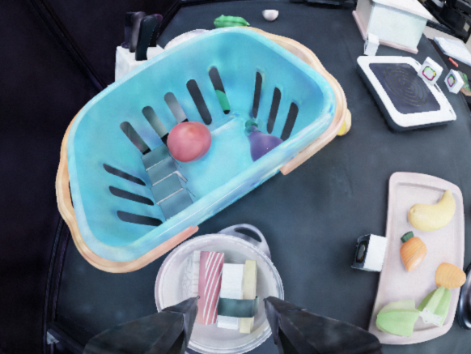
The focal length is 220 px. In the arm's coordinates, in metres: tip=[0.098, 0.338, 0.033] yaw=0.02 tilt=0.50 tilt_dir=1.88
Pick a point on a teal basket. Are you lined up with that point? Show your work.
Teal basket: pixel (99, 119)
Spot straight below the gripper: (244, 286)
Error right in the image ≈ -0.156 m
Error up in the image ≈ 0.164 m
Image right, in the arm's axes = (cos(yaw), sin(yaw)) = (cos(0.02), sin(0.02)) = (1.000, 0.020)
Image up, in the arm's axes = (-sin(yaw), cos(yaw)) = (-0.020, 1.000)
Move = error right · image right + error up · image up = -0.156 · (1.000, 0.020) + 0.164 · (-0.020, 1.000) = (-0.159, 0.161) m
New position = tip + move = (0.098, 0.338) + (-0.159, 0.161) = (-0.061, 0.499) m
Length of the move = √((-0.159)² + 0.161²) = 0.226 m
Lined up (within 0.02 m)? 0.226 ≥ 0.02, so no
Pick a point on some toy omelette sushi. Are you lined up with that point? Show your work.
Toy omelette sushi: pixel (240, 302)
Spot straight below the gripper: (244, 286)
Error right in the image ≈ -0.003 m
Error up in the image ≈ -0.015 m
Image right, in the arm's axes = (cos(yaw), sin(yaw)) = (cos(0.02), sin(0.02)) = (1.000, 0.020)
Image up, in the arm's axes = (-sin(yaw), cos(yaw)) = (-0.020, 1.000)
Move = error right · image right + error up · image up = -0.003 · (1.000, 0.020) + (-0.015) · (-0.020, 1.000) = (-0.003, -0.015) m
New position = tip + move = (0.098, 0.338) + (-0.003, -0.015) = (0.095, 0.323) m
Length of the move = √((-0.003)² + (-0.015)²) = 0.015 m
Lined up (within 0.02 m)? 0.015 < 0.02, so yes
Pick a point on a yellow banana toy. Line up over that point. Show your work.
Yellow banana toy: pixel (422, 215)
Spot straight below the gripper: (244, 286)
Error right in the image ≈ 0.214 m
Error up in the image ≈ 0.049 m
Image right, in the arm's axes = (cos(yaw), sin(yaw)) = (cos(0.02), sin(0.02)) = (1.000, 0.020)
Image up, in the arm's axes = (-sin(yaw), cos(yaw)) = (-0.020, 1.000)
Move = error right · image right + error up · image up = 0.214 · (1.000, 0.020) + 0.049 · (-0.020, 1.000) = (0.213, 0.053) m
New position = tip + move = (0.098, 0.338) + (0.213, 0.053) = (0.311, 0.391) m
Length of the move = √(0.213² + 0.053²) = 0.219 m
Lined up to begin with (within 0.02 m)? 0.219 ≥ 0.02, so no
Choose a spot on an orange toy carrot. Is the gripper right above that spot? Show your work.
Orange toy carrot: pixel (415, 247)
Spot straight below the gripper: (244, 286)
Error right in the image ≈ 0.193 m
Error up in the image ≈ 0.014 m
Image right, in the arm's axes = (cos(yaw), sin(yaw)) = (cos(0.02), sin(0.02)) = (1.000, 0.020)
Image up, in the arm's axes = (-sin(yaw), cos(yaw)) = (-0.020, 1.000)
Move = error right · image right + error up · image up = 0.193 · (1.000, 0.020) + 0.014 · (-0.020, 1.000) = (0.193, 0.018) m
New position = tip + move = (0.098, 0.338) + (0.193, 0.018) = (0.291, 0.356) m
Length of the move = √(0.193² + 0.018²) = 0.194 m
Lined up (within 0.02 m)? 0.194 ≥ 0.02, so no
